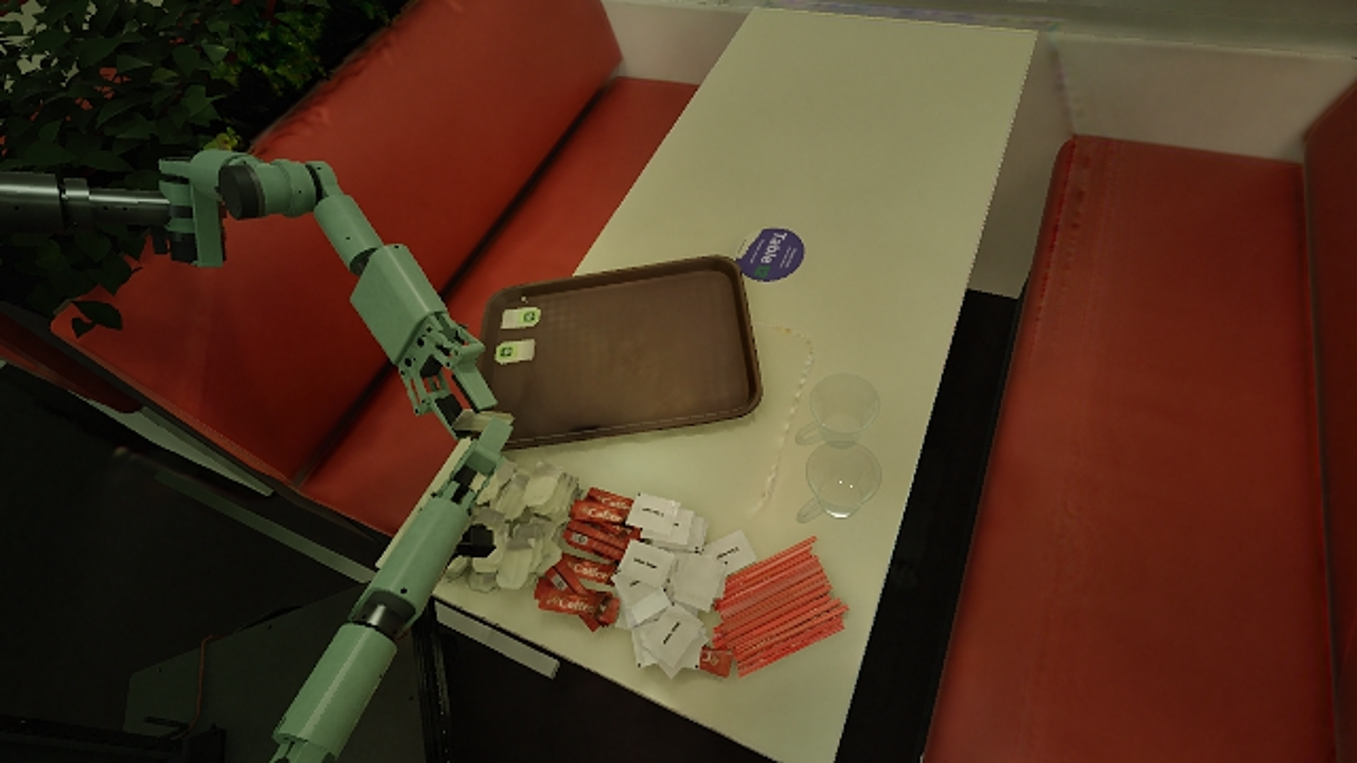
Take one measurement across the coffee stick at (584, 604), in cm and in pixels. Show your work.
Real size ≈ 9.3 cm
Edges: (541, 596), (616, 610)
Size in pixels = √((616 - 541)² + (610 - 596)²) = 76 px
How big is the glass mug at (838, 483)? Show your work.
Real size ≈ 9.2 cm
Edges: (838, 440), (838, 519)
Size in pixels = 519 - 440 = 79 px
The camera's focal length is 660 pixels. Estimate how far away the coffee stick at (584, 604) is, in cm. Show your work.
Depth = focal length · real size / size in pixels = 660 · 9.3 / 76 = 80.8 cm
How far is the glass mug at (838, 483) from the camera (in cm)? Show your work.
Depth = focal length · real size / size in pixels = 660 · 9.2 / 79 = 76.9 cm
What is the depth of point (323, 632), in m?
1.34
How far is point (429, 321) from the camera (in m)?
0.69
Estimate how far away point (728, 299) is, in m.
1.02
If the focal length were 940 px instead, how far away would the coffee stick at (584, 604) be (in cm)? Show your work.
Depth = focal length · real size / size in pixels = 940 · 9.3 / 76 = 115.0 cm
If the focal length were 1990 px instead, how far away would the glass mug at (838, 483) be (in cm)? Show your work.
Depth = focal length · real size / size in pixels = 1990 · 9.2 / 79 = 231.7 cm
